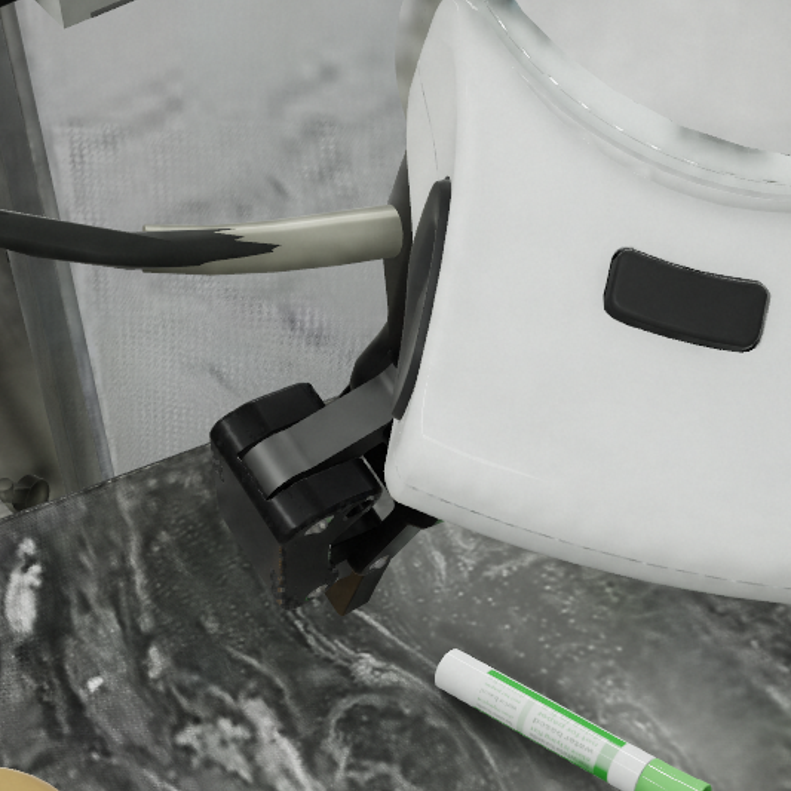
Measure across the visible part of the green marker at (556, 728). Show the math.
Physical size ≈ 9.2 cm
Endpoints: (439, 663), (640, 775)
Apparent size = √((640 - 439)² + (775 - 663)²) = 230 px
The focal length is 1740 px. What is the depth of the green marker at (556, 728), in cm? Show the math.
Distance = focal length · physical size / apparent size = 1740 · 9.2 / 230 = 69.6 cm
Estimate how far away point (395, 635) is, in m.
0.722
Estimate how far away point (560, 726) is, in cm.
66.0
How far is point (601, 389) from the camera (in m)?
0.223
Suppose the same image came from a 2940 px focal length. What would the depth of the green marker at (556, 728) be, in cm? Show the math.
Distance = focal length · physical size / apparent size = 2940 · 9.2 / 230 = 117.6 cm
